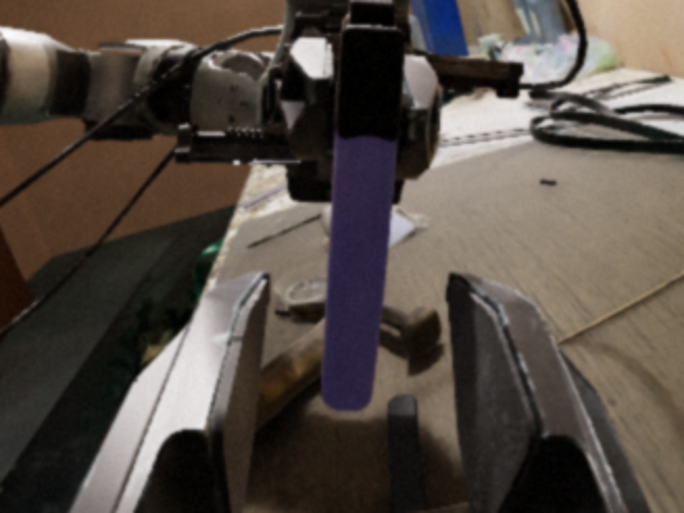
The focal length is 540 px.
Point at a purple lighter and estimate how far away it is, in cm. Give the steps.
Pixel: (361, 199)
Endpoints: (332, 202), (391, 207)
Span in pixels = √((391 - 332)² + (207 - 202)²) = 59 px
Real span ≈ 1.1 cm
Depth = focal length × real span / span in pixels = 540 × 1.1 / 59 = 10.1 cm
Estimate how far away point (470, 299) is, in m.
0.085
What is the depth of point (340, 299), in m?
0.100
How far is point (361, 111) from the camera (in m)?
0.090
